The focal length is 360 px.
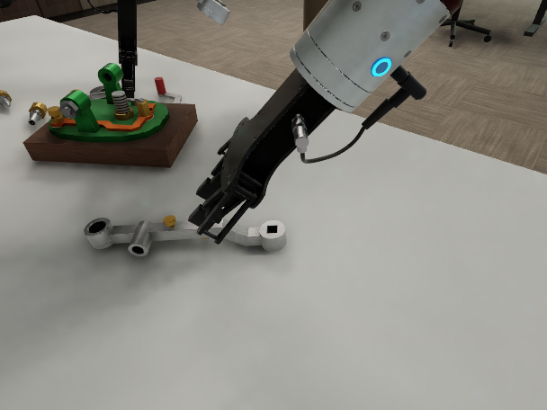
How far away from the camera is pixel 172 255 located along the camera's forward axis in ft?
1.073

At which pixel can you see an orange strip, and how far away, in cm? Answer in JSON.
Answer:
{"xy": [103, 123], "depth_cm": 43.6}

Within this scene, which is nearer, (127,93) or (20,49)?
(127,93)

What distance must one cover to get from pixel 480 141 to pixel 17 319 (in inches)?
82.21

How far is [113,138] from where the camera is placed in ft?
1.384

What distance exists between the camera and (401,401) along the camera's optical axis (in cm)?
22.9

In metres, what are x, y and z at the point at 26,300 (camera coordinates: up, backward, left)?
(-0.078, -0.293, 0.202)

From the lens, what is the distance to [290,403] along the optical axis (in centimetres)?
23.0

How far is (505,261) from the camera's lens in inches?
12.38

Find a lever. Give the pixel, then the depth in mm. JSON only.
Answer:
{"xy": [134, 234], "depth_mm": 323}

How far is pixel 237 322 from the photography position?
0.274 metres

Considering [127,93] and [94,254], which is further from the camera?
[127,93]

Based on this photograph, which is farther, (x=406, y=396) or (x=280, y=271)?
(x=280, y=271)

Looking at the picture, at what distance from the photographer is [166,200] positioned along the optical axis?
1.268 feet

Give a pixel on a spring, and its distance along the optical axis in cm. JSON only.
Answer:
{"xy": [123, 109], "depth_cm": 44.4}

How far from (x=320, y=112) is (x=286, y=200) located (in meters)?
0.168

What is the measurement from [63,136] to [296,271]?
12.88 inches

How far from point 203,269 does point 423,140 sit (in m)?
0.330

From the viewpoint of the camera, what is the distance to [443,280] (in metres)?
0.300

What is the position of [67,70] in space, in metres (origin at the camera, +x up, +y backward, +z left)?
(0.255, -0.686, 0.391)
